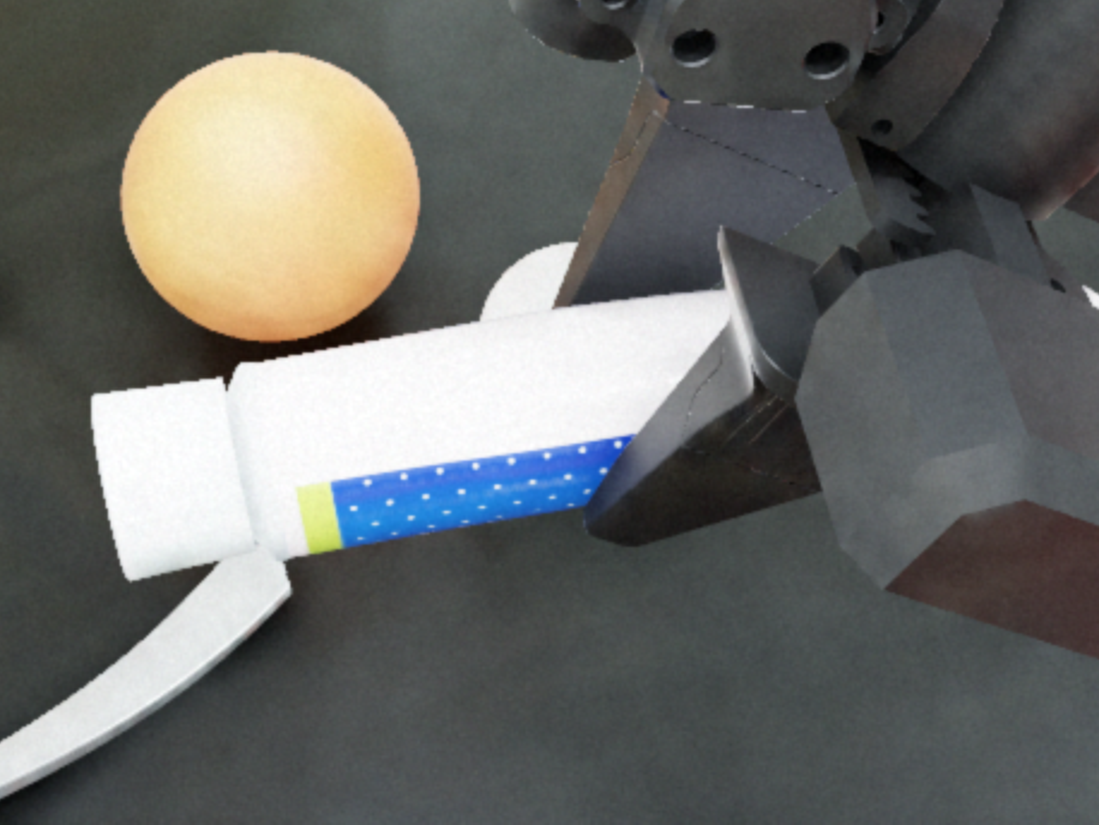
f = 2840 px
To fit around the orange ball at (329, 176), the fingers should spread 6.1 cm.
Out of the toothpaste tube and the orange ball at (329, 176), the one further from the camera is the orange ball.
